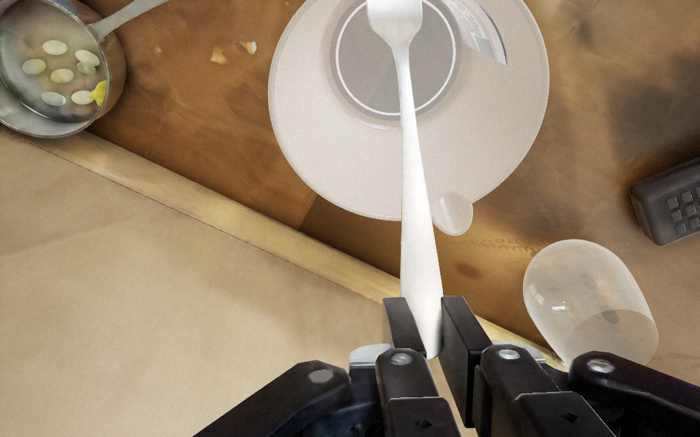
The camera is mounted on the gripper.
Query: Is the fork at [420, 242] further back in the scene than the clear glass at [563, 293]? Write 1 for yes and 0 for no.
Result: 0
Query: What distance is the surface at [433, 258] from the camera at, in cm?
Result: 16.7
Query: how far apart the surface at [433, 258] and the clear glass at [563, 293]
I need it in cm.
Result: 24.2
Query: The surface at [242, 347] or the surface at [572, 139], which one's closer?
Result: surface at [242, 347]
